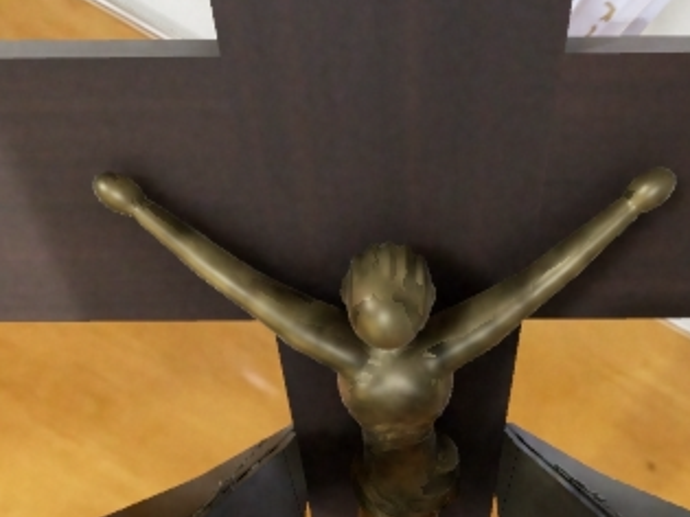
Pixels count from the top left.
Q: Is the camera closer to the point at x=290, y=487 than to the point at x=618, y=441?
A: Yes
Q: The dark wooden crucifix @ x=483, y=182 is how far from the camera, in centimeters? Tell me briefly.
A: I'd estimate 6.7 centimetres.
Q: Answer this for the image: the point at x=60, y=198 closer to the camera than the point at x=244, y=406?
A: Yes
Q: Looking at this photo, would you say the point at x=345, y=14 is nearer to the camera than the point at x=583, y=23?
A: Yes
